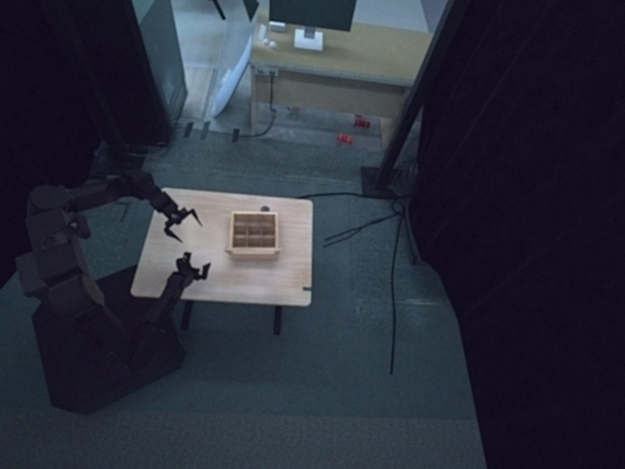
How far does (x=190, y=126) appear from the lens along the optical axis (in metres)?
3.047

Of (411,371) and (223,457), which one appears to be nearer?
(223,457)

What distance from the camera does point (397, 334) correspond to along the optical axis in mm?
2351

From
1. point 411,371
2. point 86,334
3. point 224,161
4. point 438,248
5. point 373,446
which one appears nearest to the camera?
point 86,334

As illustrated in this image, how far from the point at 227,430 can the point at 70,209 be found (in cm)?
134.8

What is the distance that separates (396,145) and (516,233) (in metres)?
1.127

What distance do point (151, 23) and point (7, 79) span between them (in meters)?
0.890

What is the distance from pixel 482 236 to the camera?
2.082 meters

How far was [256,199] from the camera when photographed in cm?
198.8

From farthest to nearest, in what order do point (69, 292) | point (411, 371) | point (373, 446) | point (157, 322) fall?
point (411, 371) > point (373, 446) > point (157, 322) > point (69, 292)

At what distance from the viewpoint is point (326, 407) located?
2077 mm

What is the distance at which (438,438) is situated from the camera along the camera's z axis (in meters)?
2.067

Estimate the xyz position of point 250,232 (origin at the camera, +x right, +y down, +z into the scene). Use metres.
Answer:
(-0.314, -0.011, 1.868)

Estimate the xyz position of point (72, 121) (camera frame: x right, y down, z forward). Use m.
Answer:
(-1.578, -0.740, 2.421)

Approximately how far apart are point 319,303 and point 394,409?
2.477ft

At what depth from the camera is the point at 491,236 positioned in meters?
1.996

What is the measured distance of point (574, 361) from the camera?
1.405 m

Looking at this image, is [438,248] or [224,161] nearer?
[438,248]

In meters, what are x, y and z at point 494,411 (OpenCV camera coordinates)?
(0.990, 0.961, 2.004)

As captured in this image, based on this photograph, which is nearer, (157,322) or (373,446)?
(157,322)

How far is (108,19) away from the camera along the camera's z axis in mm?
2046

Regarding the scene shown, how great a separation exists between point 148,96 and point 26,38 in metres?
0.684

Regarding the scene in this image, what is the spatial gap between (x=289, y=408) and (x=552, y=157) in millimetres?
1795
